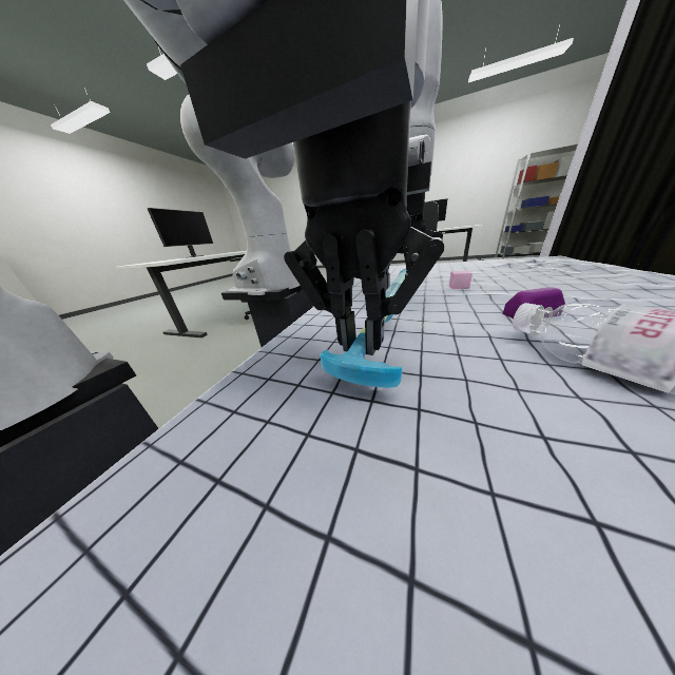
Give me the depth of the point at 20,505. I'd say 17.7 cm.
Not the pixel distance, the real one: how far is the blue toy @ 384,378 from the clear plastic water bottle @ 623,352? I get 18.7 cm.
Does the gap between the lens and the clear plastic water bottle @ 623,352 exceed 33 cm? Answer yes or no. no
